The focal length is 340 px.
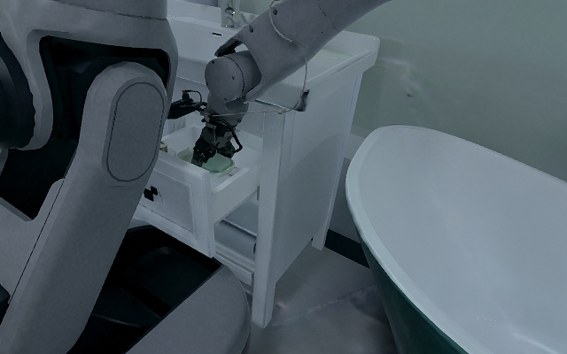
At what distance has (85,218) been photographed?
50.3 centimetres

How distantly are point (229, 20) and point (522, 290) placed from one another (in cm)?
126.4

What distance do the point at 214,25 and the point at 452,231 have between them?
1032mm

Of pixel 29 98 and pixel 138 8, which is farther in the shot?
pixel 138 8

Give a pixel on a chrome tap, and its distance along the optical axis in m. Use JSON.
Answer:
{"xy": [226, 14], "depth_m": 1.141}

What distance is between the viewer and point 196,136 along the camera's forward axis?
97.0 cm

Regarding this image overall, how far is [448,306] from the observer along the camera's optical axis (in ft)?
3.423

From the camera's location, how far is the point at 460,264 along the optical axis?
3.351 ft

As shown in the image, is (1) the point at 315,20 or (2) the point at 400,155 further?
(2) the point at 400,155

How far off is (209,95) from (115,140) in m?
0.213

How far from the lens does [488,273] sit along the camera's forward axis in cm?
103.2

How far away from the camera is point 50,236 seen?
18.79 inches

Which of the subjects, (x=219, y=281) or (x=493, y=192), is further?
(x=493, y=192)

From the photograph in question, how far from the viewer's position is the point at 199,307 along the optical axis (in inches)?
29.26

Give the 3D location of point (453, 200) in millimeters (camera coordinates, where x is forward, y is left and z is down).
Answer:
(974, -485, 67)

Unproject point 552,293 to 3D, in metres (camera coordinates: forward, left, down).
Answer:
(0.990, -0.780, 0.338)

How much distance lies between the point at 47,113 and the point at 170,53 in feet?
0.685

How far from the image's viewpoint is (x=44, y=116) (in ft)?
1.449
